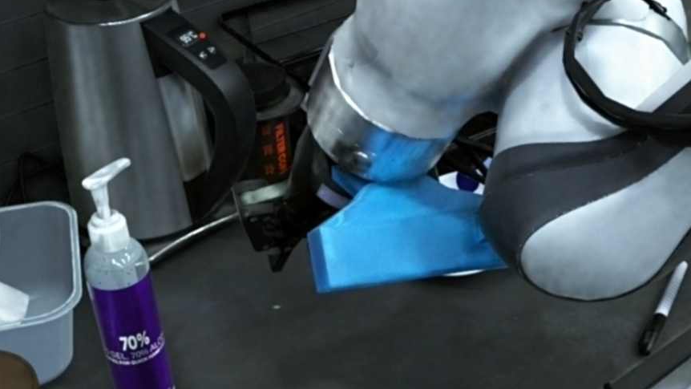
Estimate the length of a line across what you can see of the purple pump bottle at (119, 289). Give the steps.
True size: about 4.7 cm
Edge pixels: (89, 295), (152, 283)
Size in the image = sqrt((152 - 89)^2 + (295 - 283)^2) = 64 px
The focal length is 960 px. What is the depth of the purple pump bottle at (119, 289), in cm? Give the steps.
Distance = focal length * true size / size in the image = 960 * 4.7 / 64 = 70.5 cm
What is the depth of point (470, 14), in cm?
44.1
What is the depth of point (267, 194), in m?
0.622
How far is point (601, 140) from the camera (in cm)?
41.4
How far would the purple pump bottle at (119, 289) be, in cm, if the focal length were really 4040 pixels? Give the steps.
Distance = focal length * true size / size in the image = 4040 * 4.7 / 64 = 296.7 cm
